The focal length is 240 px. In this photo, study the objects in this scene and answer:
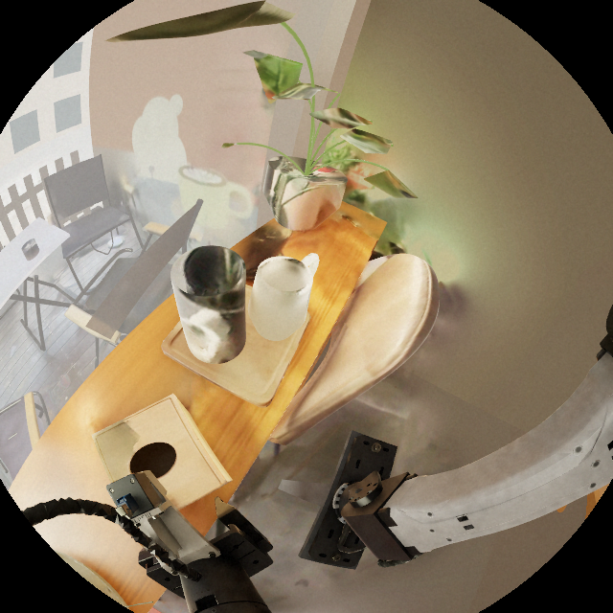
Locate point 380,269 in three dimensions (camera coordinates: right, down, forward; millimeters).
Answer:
(182, -90, 570)

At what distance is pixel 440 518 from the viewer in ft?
0.330

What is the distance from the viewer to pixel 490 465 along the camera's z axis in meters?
0.101

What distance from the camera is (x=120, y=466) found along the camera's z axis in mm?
158

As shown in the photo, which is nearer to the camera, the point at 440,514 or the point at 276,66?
the point at 440,514

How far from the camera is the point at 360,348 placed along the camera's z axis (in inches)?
17.21

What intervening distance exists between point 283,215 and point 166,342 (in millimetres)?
419

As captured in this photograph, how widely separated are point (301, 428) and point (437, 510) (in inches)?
9.24

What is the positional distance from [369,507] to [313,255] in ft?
1.103

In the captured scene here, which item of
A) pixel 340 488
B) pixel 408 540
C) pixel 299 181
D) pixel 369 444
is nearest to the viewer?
pixel 408 540

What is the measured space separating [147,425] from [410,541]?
273 millimetres

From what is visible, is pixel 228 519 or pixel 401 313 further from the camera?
pixel 401 313

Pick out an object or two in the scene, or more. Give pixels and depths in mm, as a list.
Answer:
- cylindrical container (218, 275): 332 mm
- broad leaf plant (289, 180): 506 mm
- white jug (278, 320): 341 mm

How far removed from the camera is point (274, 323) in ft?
1.134

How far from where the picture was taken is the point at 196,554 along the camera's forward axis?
0.100 meters

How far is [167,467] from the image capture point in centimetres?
23.3

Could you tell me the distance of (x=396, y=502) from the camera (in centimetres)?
13.8

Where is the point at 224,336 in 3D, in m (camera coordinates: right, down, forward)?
(-0.108, 0.040, 0.304)
